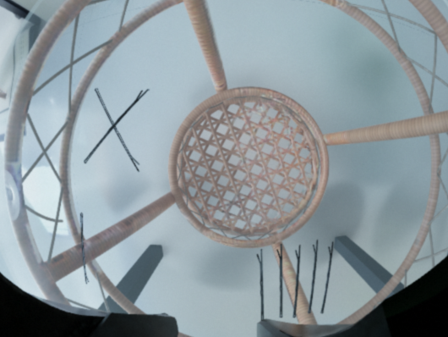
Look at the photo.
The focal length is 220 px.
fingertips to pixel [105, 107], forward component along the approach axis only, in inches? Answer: Something like 1.5in.
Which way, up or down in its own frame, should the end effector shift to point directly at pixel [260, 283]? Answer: Move the gripper down.
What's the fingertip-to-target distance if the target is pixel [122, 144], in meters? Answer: I'd put it at 0.096m.
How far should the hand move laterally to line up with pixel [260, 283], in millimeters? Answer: 23mm to the right, more or less.
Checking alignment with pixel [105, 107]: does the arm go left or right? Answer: For pixel [105, 107], it's left.
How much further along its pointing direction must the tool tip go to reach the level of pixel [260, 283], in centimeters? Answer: That'd be 4.0cm.
